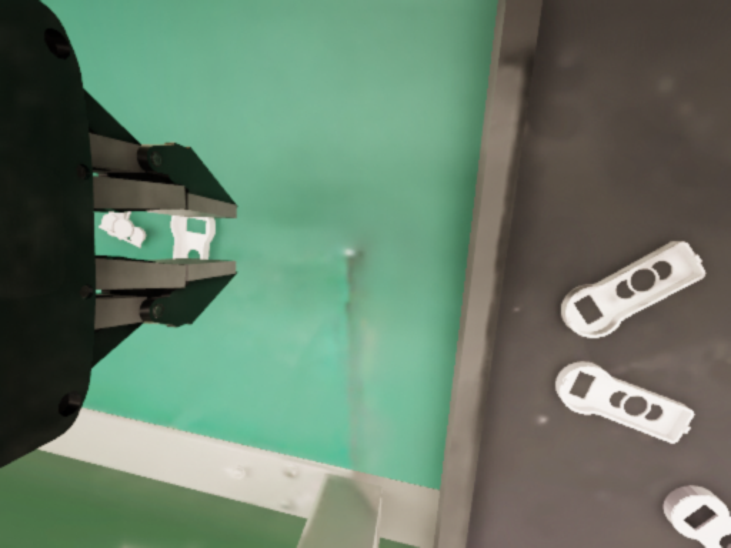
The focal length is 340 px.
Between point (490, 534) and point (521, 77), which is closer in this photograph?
point (521, 77)

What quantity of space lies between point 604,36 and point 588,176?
5.7 centimetres

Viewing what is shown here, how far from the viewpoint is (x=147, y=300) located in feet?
0.36

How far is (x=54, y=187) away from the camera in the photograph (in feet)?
0.21

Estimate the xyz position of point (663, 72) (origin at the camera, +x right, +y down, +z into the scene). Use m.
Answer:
(0.125, -0.085, 0.143)

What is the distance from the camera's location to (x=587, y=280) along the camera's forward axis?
0.527ft

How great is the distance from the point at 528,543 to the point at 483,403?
92 millimetres

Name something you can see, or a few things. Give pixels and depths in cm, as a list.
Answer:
- white perforated slab [690, 263]: 15.1 cm

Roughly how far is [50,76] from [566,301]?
0.19 metres

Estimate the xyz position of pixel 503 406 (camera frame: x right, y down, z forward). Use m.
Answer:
(0.071, 0.068, 0.177)

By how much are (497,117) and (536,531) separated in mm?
213

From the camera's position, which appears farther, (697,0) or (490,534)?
(490,534)

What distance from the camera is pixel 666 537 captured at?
6.83 inches

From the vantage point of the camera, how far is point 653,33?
0.14m

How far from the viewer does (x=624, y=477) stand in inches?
6.78

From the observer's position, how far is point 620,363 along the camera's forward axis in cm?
16.4

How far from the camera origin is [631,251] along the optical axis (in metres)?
0.16

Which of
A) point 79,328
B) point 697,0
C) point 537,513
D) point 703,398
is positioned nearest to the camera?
point 79,328
